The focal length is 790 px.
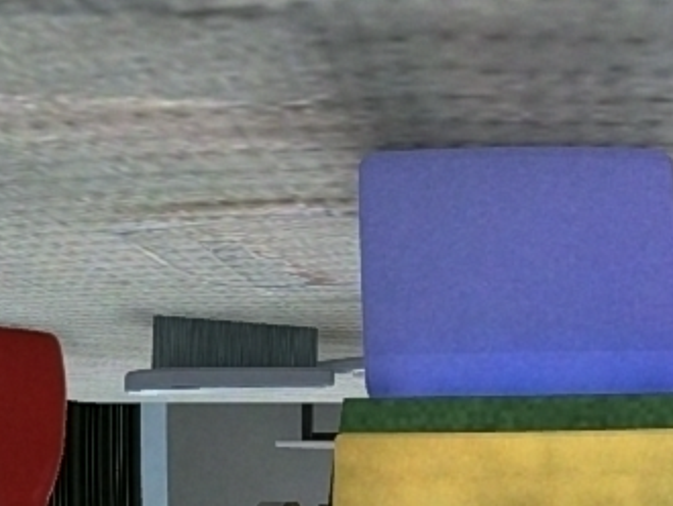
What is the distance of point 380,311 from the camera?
0.529ft

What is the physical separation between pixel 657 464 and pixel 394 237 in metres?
0.070

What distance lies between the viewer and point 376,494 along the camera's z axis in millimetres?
141

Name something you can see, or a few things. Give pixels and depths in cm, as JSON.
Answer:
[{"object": "yellow sponge block", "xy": [474, 447], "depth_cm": 13.9}, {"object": "gray cleaning brush", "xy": [180, 362], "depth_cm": 37.2}]

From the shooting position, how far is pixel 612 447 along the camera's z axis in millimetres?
133

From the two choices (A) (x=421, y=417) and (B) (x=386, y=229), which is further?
(B) (x=386, y=229)

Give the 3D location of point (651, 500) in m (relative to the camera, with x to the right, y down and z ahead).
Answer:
(0.056, 0.044, 0.129)

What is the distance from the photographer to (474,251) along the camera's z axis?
159mm

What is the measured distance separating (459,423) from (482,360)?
0.054ft

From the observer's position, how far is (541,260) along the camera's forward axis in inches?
6.14

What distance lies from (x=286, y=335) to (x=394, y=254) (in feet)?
0.788

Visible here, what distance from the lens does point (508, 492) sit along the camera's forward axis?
0.444 ft

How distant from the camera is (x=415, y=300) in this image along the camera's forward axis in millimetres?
160

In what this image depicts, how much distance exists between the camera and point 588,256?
0.506 ft

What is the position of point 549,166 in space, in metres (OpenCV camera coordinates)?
(0.044, -0.019, 0.161)

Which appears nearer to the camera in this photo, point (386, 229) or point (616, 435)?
point (616, 435)

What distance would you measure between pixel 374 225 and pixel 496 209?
1.02 inches
